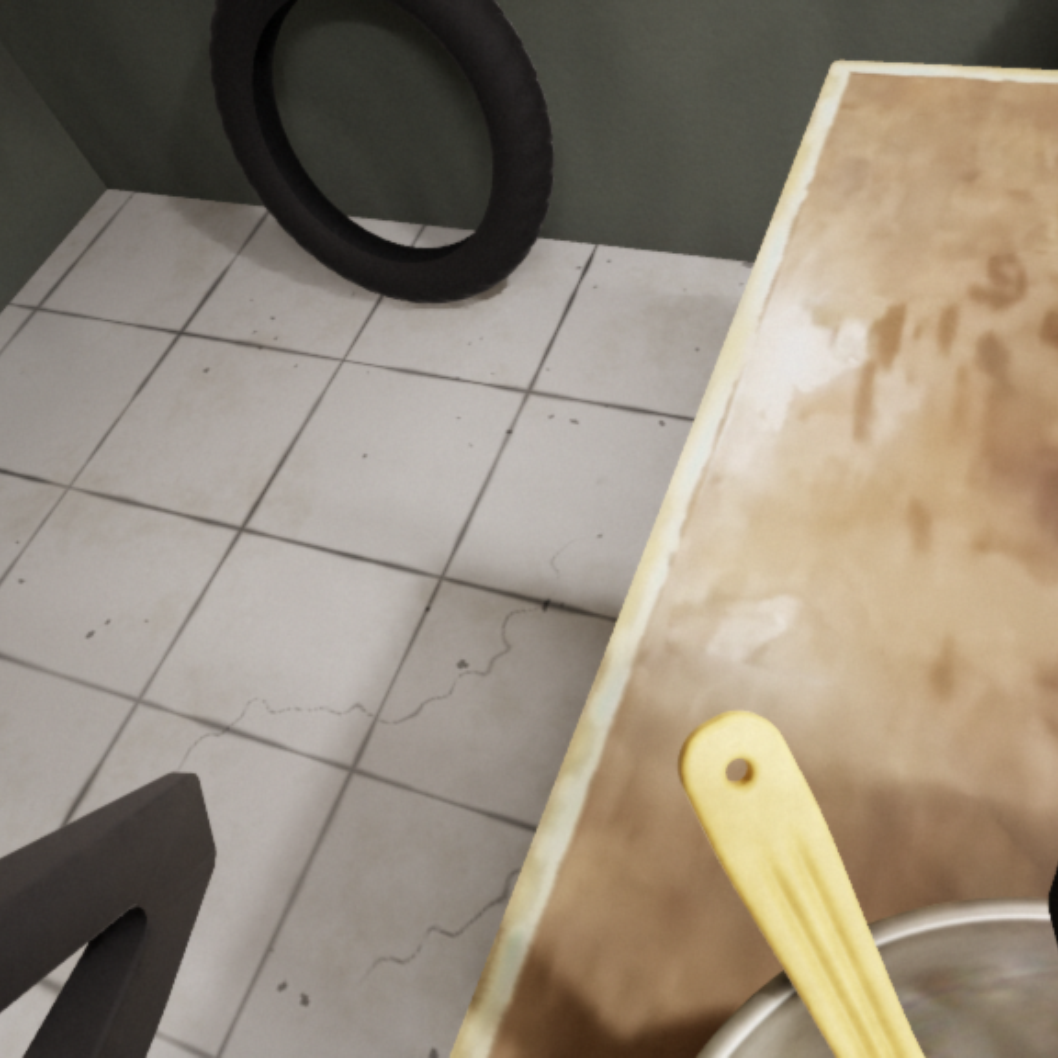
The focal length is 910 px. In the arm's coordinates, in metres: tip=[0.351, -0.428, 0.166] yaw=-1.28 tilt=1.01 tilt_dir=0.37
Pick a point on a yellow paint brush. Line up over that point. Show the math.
Yellow paint brush: pixel (829, 967)
Where the gripper would land: (706, 984)
Error right in the picture: about 0.029 m
Error up in the picture: about -0.002 m
Picture right, in the arm's axes = (cos(yaw), sin(yaw)) = (cos(-1.28), sin(-1.28)) = (0.287, -0.958)
Picture up, in the arm's axes = (-sin(yaw), cos(yaw)) = (0.958, 0.287)
Move = error right * picture right + error up * picture up = 0.029 * (0.287, -0.958) + (-0.002) * (0.958, 0.287) = (0.006, -0.028) m
New position = tip + move = (0.351, -0.428) + (0.006, -0.028) = (0.357, -0.456) m
Distance to move = sqrt(0.006^2 + (-0.028)^2) = 0.029 m
Lined up to begin with (within 0.02 m)? 0.029 >= 0.02, so no
